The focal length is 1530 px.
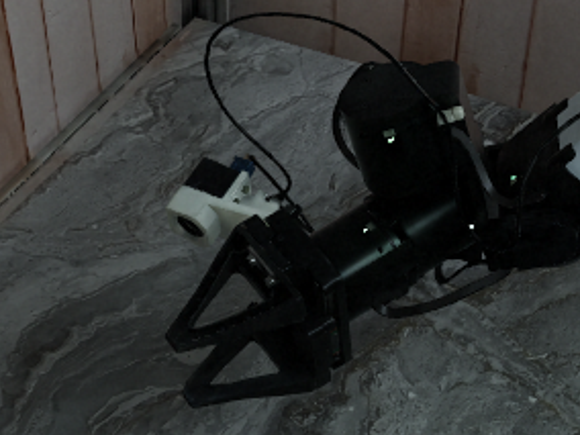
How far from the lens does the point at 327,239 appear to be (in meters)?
0.917

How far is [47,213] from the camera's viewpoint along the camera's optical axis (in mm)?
1251

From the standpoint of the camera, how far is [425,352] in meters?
1.136

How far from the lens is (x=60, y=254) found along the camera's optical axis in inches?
47.66

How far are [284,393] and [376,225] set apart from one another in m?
0.121

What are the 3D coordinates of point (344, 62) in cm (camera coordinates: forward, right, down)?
(143.8, 5.0, -14.4)

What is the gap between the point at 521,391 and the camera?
110.8cm

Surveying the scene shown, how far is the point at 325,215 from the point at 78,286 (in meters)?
0.216

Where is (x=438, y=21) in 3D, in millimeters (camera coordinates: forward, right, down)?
(1446, 138, -183)

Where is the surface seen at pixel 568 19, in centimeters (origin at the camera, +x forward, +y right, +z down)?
(138.7, 24.8, -17.6)

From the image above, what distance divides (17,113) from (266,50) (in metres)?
0.265

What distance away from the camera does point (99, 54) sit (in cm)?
140.8

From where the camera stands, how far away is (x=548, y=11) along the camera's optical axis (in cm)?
139.2

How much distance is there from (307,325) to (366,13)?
0.630 metres

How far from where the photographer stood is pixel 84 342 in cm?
113.3

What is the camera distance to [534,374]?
1122 millimetres
